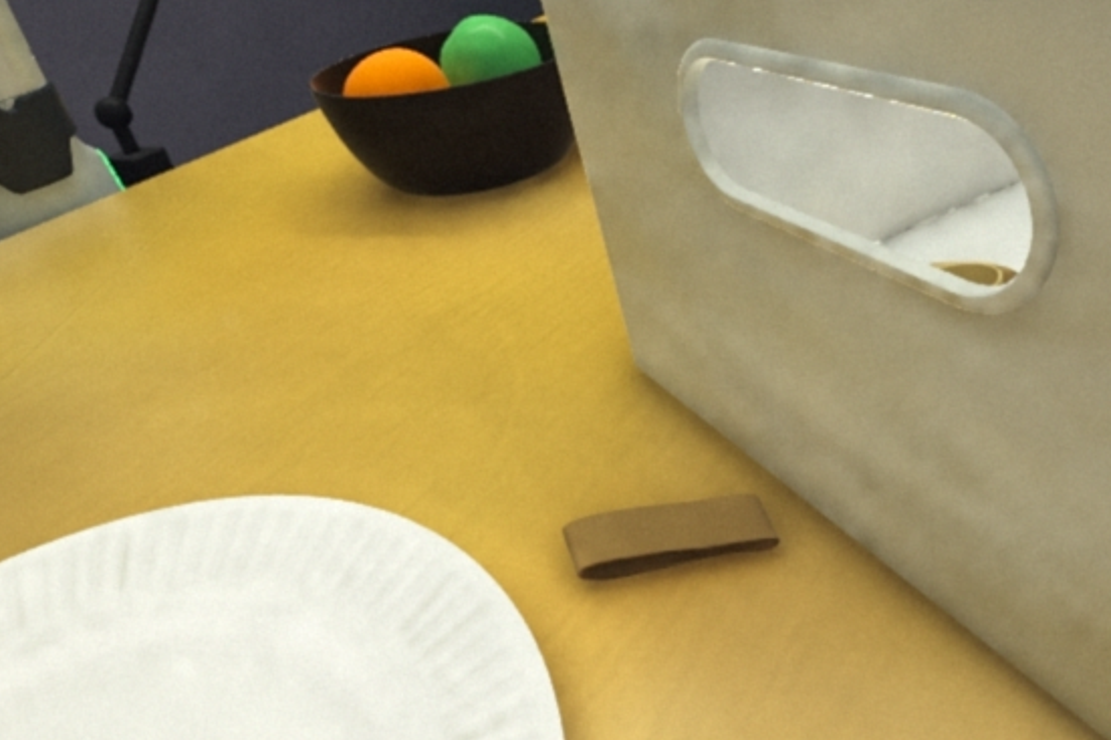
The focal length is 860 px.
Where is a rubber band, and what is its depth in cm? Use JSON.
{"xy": [738, 521], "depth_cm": 23.6}
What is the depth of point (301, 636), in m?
0.223
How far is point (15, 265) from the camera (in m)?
0.504
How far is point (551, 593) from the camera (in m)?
0.234
